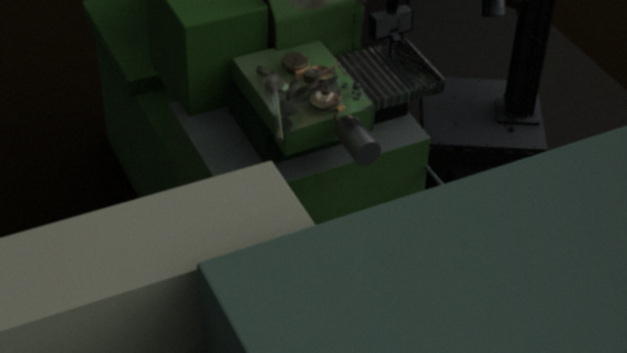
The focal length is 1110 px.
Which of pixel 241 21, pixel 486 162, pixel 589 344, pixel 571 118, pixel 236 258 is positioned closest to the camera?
pixel 589 344

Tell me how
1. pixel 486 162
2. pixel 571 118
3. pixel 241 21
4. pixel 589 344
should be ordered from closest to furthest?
pixel 589 344
pixel 241 21
pixel 486 162
pixel 571 118

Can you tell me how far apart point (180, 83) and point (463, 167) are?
154.1 cm

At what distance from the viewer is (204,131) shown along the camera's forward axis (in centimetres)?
388.7

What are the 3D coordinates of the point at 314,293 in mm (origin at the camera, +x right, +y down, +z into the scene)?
(3, 249, 2373)

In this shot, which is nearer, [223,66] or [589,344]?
[589,344]

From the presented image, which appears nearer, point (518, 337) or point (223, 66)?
point (518, 337)

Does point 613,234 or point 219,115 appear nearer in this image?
point 613,234

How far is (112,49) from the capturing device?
15.377ft

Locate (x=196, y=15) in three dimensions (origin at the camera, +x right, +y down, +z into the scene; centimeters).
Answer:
(-39.4, -54.3, 375.4)

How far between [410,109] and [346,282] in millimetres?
3318

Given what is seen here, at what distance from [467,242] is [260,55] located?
62.23 inches

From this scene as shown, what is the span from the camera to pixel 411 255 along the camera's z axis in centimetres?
246.3

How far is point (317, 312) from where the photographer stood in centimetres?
233.3

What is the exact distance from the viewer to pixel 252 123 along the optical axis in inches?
148.09

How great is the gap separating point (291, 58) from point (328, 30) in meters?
0.217

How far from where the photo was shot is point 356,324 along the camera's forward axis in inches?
90.96

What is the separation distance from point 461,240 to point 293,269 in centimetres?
38.8

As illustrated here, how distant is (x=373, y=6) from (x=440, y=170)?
3.672 feet

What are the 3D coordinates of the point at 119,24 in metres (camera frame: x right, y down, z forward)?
(-0.844, -0.661, 4.833)

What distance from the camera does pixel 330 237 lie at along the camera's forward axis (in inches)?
98.46

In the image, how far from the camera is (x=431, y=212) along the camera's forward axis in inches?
101.13

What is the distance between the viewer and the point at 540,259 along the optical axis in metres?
2.460
